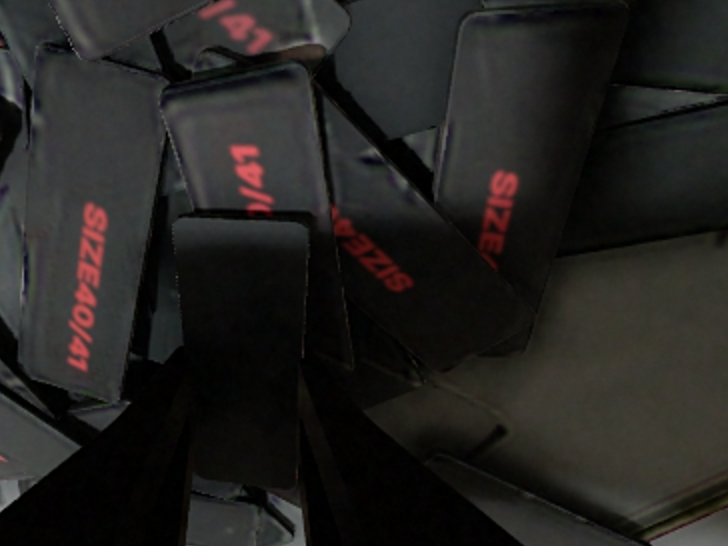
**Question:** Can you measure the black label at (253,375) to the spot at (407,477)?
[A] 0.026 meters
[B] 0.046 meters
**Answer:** B

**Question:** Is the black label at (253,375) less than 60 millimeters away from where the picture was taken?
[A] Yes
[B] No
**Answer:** B

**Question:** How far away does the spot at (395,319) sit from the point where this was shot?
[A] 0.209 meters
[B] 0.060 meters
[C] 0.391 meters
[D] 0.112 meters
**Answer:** D

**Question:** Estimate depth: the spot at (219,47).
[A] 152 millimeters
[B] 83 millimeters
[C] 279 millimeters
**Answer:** B

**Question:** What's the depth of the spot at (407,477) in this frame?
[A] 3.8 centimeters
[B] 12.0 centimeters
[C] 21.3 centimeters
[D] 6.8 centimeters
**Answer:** D

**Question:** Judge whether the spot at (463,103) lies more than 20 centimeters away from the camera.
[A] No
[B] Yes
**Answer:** A

